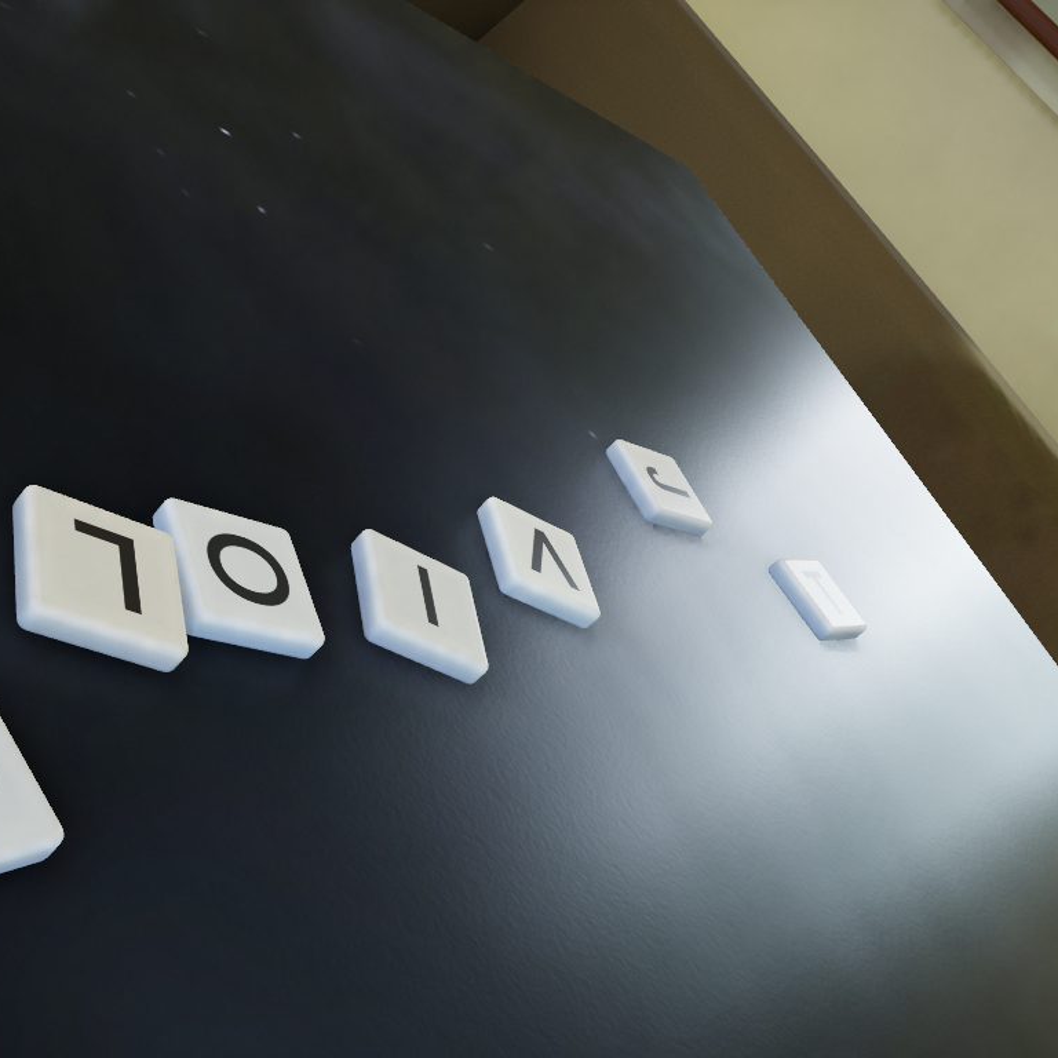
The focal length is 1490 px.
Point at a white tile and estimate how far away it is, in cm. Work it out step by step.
Position in the image: (70, 593)
Opposite edges: (14, 552), (181, 603)
Size in pixels = sqrt((181 - 14)^2 + (603 - 552)^2) = 175 px
True size ≈ 1.9 cm
Distance from the camera = focal length * true size / size in pixels = 1490 * 1.9 / 175 = 16.2 cm
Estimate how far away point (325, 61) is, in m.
0.33
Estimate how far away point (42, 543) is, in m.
0.15
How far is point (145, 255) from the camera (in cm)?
21.9
